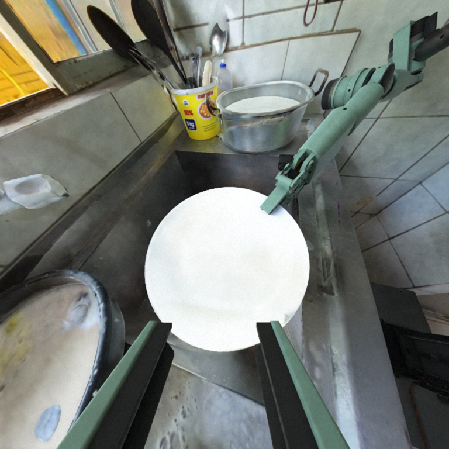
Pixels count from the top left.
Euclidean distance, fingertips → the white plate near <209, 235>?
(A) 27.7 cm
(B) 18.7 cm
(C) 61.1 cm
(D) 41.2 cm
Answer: (B) 18.7 cm
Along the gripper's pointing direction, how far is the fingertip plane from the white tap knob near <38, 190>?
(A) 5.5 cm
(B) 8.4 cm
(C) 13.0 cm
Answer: (C) 13.0 cm
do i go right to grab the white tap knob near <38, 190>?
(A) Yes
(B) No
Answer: (B) No
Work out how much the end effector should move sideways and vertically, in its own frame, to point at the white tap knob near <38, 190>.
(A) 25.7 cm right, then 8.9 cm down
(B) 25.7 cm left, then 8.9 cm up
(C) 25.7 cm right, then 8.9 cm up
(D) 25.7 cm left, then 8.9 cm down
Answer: (B) 25.7 cm left, then 8.9 cm up
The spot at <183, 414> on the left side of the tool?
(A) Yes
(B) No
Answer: (A) Yes
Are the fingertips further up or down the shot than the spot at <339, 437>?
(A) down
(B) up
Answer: (B) up
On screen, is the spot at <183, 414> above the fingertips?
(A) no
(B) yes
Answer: (A) no
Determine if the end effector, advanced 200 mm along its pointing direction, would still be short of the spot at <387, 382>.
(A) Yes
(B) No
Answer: (B) No
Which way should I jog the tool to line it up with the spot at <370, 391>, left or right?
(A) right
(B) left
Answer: (A) right
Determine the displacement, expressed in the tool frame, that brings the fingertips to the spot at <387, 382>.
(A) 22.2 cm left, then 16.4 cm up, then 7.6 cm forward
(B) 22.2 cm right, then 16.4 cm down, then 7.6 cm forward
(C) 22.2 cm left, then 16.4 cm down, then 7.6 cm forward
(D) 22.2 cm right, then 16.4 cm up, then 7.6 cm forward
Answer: (B) 22.2 cm right, then 16.4 cm down, then 7.6 cm forward
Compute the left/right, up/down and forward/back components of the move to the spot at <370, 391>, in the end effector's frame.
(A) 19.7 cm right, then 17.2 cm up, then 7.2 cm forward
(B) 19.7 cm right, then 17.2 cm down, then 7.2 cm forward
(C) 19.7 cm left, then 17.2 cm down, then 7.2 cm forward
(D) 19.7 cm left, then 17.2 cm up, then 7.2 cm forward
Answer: (B) 19.7 cm right, then 17.2 cm down, then 7.2 cm forward
